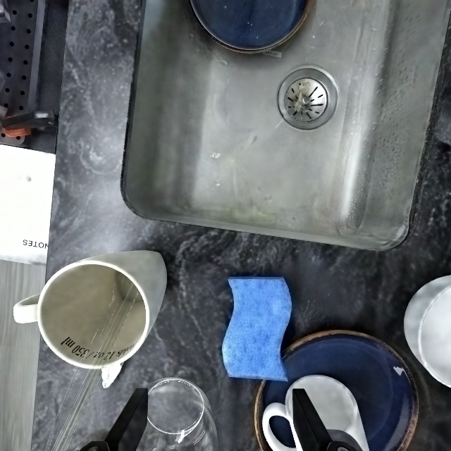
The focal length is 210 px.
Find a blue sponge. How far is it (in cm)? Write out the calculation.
Location: (266, 318)
Opposite edges: (254, 378), (259, 277)
Size in pixels = sqrt((259 - 254)^2 + (378 - 277)^2) = 101 px
Physical size: about 11.7 cm
Distance from the camera = focal length * physical size / size in pixels = 210 * 11.7 / 101 = 24.3 cm
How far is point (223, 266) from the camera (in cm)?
28.6
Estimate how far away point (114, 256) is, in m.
0.19
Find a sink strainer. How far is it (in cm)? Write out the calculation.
Location: (308, 92)
Opposite edges: (306, 78), (306, 121)
Size in pixels = 121 - 78 = 43 px
Physical size: about 8.3 cm
Distance from the camera = focal length * physical size / size in pixels = 210 * 8.3 / 43 = 40.5 cm
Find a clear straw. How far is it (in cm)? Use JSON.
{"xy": [68, 428], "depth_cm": 14.0}
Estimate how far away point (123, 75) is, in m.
0.27
